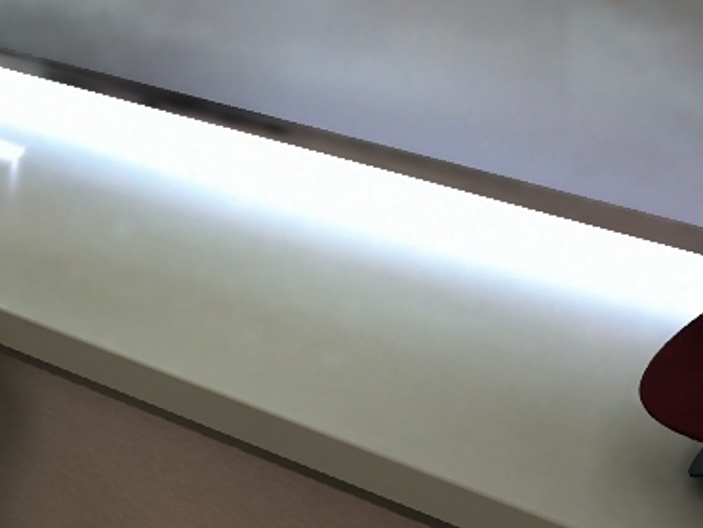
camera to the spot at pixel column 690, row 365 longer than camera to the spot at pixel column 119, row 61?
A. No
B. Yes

A.

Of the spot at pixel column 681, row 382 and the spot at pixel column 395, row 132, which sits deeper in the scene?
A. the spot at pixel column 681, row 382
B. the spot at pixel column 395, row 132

B.

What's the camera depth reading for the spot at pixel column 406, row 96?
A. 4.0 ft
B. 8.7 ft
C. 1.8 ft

A.

